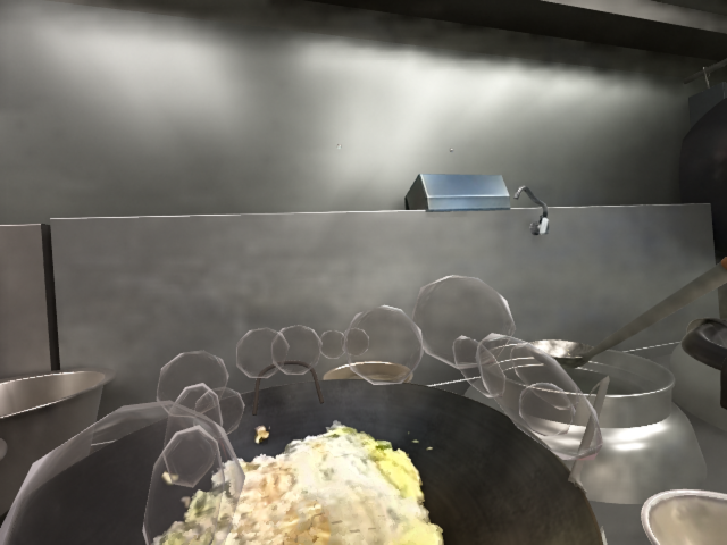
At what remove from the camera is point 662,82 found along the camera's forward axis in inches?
51.98

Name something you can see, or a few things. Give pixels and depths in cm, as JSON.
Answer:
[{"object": "steel ladle", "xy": [675, 301], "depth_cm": 46.3}]

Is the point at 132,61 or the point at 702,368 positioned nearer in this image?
the point at 702,368

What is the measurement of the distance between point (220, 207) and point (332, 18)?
2.104 ft

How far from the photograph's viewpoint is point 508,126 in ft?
3.68

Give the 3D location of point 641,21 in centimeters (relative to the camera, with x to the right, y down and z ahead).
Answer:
(94.5, -85.6, 113.2)

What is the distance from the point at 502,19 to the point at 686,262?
101.9 centimetres

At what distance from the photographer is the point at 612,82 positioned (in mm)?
1250

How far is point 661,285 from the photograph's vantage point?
1.10 m

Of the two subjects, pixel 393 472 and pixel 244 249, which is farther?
pixel 244 249

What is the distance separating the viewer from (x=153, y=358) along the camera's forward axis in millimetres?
706

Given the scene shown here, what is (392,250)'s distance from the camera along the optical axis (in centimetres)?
85.3

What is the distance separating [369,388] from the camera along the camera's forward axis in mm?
505

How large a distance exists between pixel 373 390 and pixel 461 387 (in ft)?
1.58

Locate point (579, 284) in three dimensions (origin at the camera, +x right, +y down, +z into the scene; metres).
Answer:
(0.656, 0.036, 1.008)

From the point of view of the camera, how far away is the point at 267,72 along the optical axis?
3.004 ft

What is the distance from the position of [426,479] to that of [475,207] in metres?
0.72

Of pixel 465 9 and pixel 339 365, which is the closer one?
pixel 339 365
